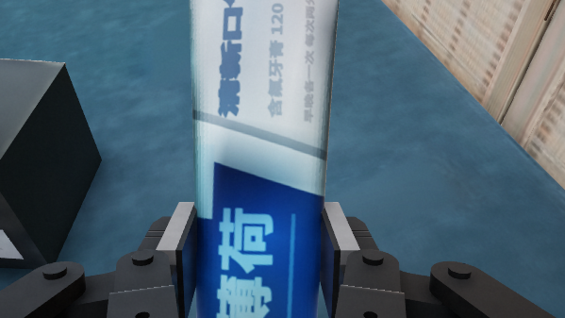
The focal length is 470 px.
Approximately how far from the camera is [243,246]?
13.5cm

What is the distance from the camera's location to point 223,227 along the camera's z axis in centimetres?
13.7

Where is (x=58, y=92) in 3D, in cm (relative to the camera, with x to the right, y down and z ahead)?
(-15.2, -4.5, 31.5)

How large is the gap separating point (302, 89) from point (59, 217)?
0.253m

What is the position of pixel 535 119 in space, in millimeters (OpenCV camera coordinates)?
(214, -34, 409)

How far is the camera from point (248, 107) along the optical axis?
14.0cm

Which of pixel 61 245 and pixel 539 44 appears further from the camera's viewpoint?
pixel 539 44

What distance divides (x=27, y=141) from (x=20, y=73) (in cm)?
6.0

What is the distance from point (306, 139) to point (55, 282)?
76 mm

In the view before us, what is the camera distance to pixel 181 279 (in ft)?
0.396

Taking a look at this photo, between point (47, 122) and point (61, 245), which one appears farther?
point (61, 245)

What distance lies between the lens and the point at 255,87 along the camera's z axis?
0.141m

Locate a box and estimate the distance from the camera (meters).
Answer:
(8, 186), 0.268 meters

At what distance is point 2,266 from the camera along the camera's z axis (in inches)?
12.57

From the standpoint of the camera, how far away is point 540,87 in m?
0.398

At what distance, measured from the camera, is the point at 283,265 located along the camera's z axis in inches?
5.33

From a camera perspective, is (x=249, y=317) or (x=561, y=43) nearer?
(x=249, y=317)

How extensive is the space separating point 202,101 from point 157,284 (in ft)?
0.206
